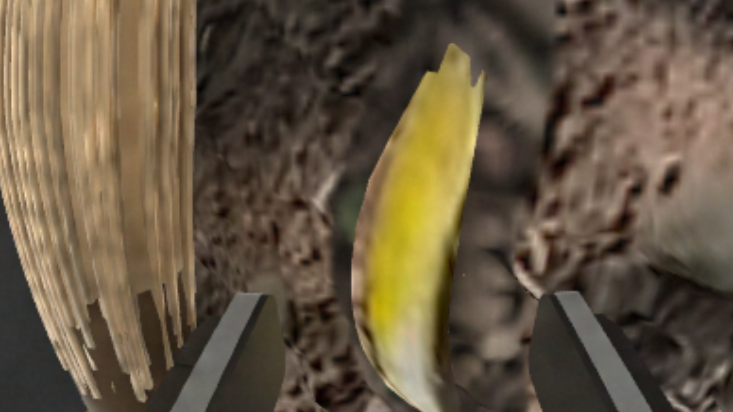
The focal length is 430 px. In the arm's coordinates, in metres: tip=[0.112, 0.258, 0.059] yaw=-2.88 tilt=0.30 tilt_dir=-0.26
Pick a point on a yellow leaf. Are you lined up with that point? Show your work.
Yellow leaf: pixel (444, 106)
Spot straight below the gripper: (429, 298)
Gap right in the picture ~ 0.002 m
Gap up in the picture ~ 0.045 m
Picture right, in the arm's axes = (cos(yaw), sin(yaw)) = (cos(-2.88), sin(-2.88)) = (-0.966, -0.259)
Picture up, in the arm's axes = (-sin(yaw), cos(yaw)) = (0.259, -0.966)
Move = gap right * picture right + gap up * picture up = 0.002 * (-0.966, -0.259) + 0.045 * (0.259, -0.966) = (0.010, -0.044) m
Goal = tip + move = (0.112, 0.258) + (0.010, -0.044) = (0.122, 0.214) m
Length of the move = sqrt(0.010**2 + (-0.044)**2) = 0.045 m
Lined up (within 0.02 m)? 0.045 >= 0.02, so no
